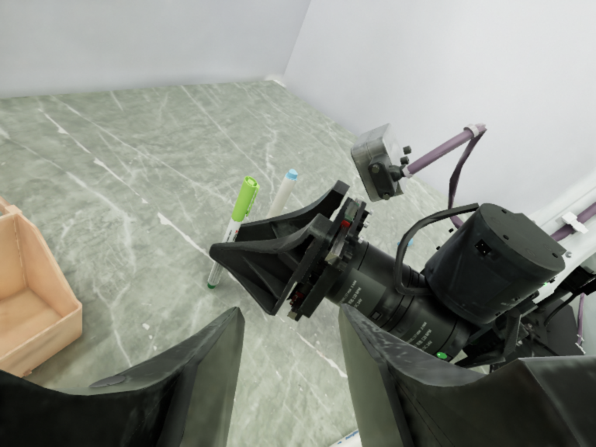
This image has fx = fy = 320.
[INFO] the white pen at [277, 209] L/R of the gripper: Left.
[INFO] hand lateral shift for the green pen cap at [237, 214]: Left: 0.045m.
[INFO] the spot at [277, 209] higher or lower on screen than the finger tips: Higher.
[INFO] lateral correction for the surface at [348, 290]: Right: 0.042m.
